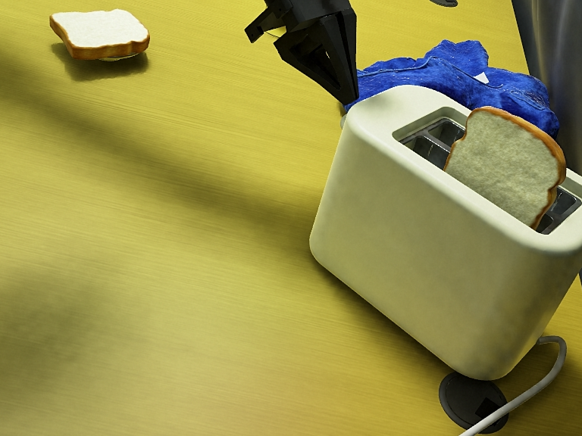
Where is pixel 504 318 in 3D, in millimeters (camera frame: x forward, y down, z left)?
(533, 79, -167)

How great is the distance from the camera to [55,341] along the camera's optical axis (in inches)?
21.61

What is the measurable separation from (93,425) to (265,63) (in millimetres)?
581

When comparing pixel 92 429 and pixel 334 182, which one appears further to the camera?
pixel 334 182

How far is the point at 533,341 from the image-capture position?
1.959 feet

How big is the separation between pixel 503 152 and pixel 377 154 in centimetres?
9.9

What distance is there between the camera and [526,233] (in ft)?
1.619

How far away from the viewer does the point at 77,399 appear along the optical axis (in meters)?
0.515

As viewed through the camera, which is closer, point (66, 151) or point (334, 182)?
point (334, 182)

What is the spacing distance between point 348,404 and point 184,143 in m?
0.361

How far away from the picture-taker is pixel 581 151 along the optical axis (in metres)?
0.795

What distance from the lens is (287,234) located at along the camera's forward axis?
2.273 ft

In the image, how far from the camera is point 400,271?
58.4 cm

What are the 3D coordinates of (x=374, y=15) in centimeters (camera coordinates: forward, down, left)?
(113.8, -33.6, -13.9)

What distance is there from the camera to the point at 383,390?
0.570m

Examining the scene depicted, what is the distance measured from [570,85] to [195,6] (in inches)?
21.57

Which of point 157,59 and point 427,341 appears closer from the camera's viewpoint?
point 427,341
